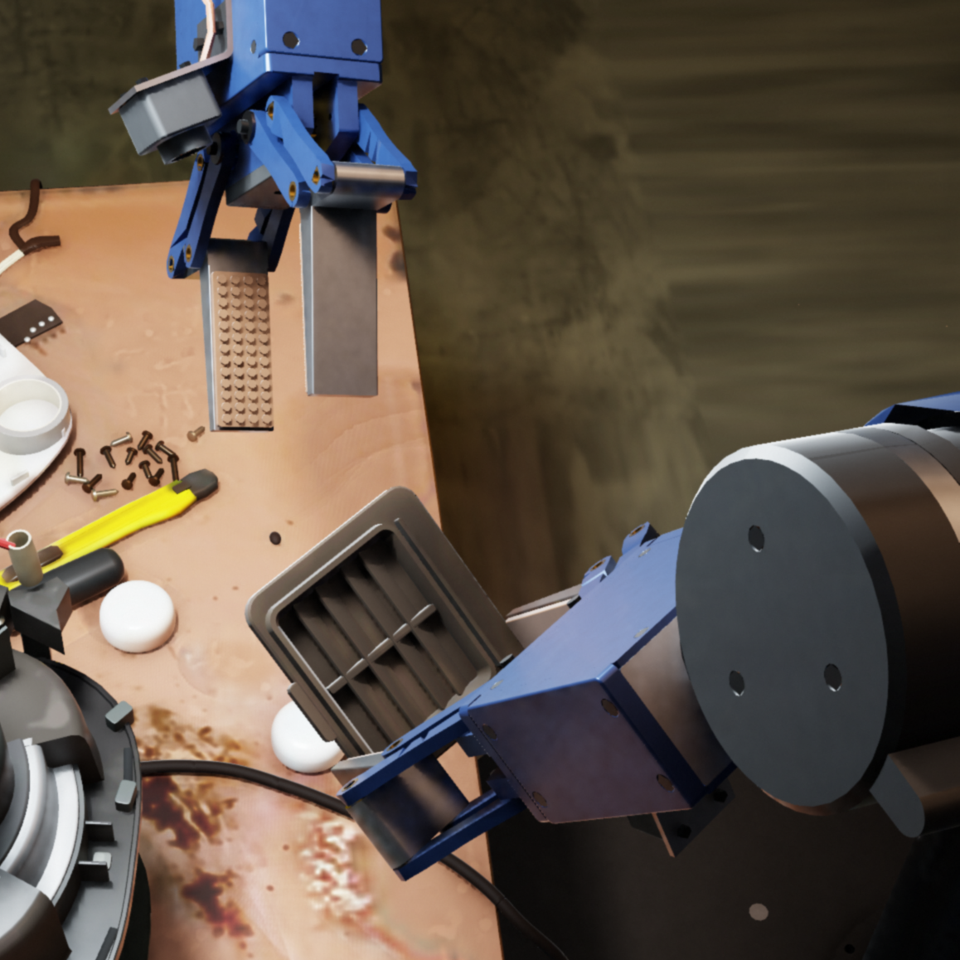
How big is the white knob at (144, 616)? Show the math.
True span ≈ 3.9 cm
Edge pixels: (99, 616), (175, 616)
Span in the image = 175 − 99 = 76 px
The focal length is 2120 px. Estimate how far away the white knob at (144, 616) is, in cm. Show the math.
Depth = focal length × true span / span in the image = 2120 × 3.9 / 76 = 108.8 cm
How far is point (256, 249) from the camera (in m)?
0.731
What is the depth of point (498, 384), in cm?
214.1
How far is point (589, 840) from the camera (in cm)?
137.6
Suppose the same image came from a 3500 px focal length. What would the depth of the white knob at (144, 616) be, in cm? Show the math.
Depth = focal length × true span / span in the image = 3500 × 3.9 / 76 = 179.6 cm
